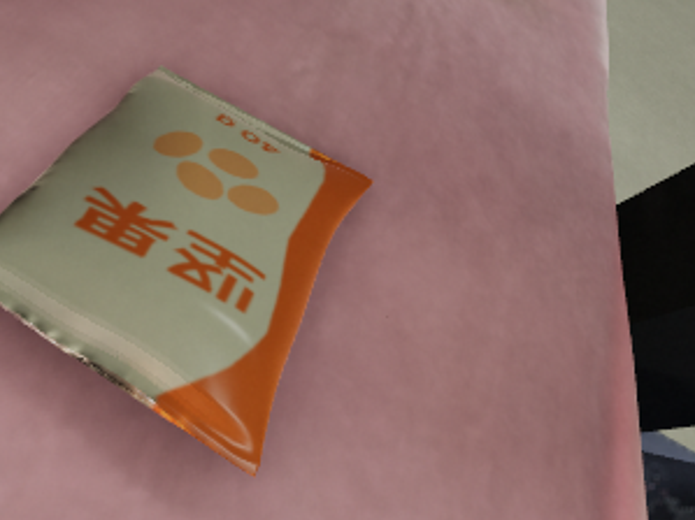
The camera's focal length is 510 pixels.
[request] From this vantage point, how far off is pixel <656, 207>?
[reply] Around 49.0 centimeters
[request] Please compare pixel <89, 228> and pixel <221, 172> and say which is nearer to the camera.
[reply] Pixel <89, 228>
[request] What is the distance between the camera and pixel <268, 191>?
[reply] Around 16.6 centimeters
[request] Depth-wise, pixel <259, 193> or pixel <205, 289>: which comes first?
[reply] Pixel <205, 289>
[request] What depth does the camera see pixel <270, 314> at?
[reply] Around 14.2 centimeters
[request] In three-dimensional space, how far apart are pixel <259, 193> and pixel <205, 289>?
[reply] Around 4.3 centimeters
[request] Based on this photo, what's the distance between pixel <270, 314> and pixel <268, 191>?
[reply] Around 4.5 centimeters
